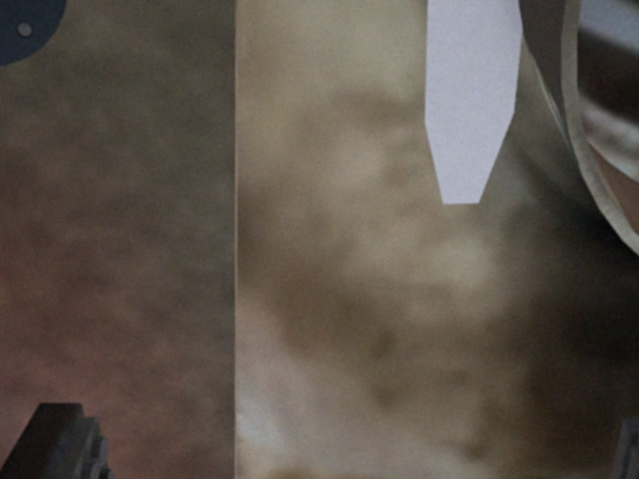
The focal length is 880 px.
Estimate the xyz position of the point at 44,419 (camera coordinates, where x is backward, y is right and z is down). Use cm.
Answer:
(-10.1, -3.0, 2.0)

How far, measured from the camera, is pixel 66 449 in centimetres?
9.8

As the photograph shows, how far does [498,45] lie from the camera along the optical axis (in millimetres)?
178

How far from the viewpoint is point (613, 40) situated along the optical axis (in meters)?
0.169

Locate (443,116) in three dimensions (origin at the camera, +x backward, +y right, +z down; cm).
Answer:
(-18.6, 2.6, -2.6)

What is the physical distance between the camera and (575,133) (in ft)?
0.469

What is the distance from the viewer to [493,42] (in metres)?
0.177

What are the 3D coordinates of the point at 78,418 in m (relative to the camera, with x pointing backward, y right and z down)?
(-0.102, -0.027, 0.020)

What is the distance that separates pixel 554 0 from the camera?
0.447 ft

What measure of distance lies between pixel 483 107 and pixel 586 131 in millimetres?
22

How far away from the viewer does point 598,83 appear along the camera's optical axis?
0.570ft

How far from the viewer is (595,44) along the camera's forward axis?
169 mm

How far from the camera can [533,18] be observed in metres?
0.153
